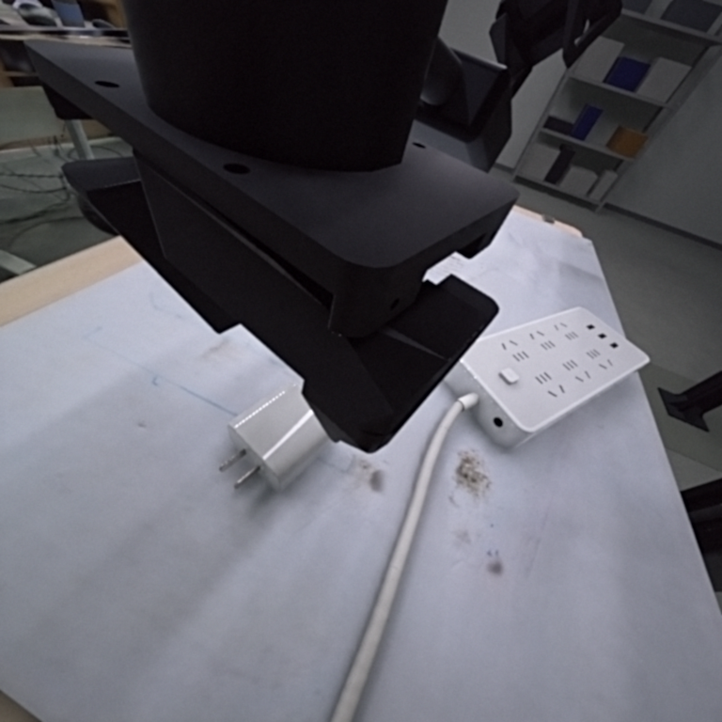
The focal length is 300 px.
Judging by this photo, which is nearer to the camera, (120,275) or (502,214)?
(502,214)

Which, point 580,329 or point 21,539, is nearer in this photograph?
point 21,539

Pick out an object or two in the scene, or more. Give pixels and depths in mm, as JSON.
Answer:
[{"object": "white wall charger", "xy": [281, 447], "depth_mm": 164}, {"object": "white power strip", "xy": [580, 356], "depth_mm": 277}, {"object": "white power cord", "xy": [389, 588], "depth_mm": 149}]

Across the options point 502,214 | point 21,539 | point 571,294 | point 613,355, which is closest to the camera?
point 502,214

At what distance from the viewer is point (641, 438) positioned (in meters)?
0.27

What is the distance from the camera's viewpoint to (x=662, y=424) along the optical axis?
4.266ft

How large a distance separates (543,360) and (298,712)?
10.81 inches

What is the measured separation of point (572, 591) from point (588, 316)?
0.28 metres

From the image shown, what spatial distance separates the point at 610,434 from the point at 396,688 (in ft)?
0.84

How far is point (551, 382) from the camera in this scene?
245mm

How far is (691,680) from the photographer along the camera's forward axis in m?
0.16

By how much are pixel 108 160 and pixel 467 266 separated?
1.298 feet

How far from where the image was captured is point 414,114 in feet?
0.20

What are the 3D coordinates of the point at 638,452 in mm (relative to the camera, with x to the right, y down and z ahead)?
(239, 79, 256)

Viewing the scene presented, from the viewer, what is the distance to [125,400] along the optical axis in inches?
7.54

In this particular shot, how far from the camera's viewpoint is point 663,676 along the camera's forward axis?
157mm

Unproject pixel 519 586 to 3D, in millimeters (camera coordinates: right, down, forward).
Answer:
(91, 129, 170)

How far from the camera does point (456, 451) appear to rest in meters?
0.22
